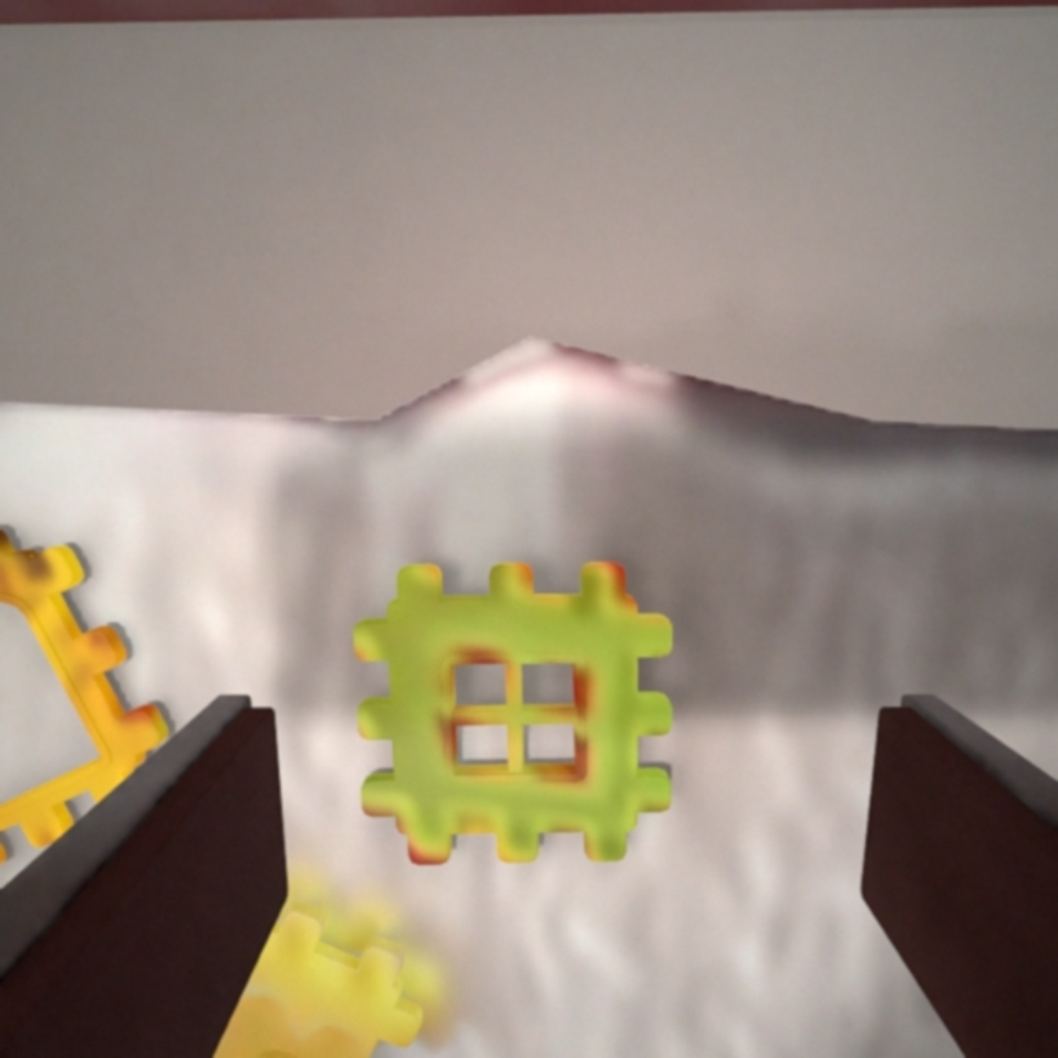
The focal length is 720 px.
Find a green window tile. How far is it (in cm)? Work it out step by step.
Position in the image: (415, 700)
Opposite edges: (356, 715), (672, 710)
Apparent span = sqrt((672 - 356)^2 + (715 - 710)^2) = 316 px
Actual span: about 5.4 cm
Depth = focal length * actual span / apparent span = 720 * 5.4 / 316 = 12.3 cm
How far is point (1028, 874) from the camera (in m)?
0.054
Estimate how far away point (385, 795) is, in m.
0.125
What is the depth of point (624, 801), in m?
0.125
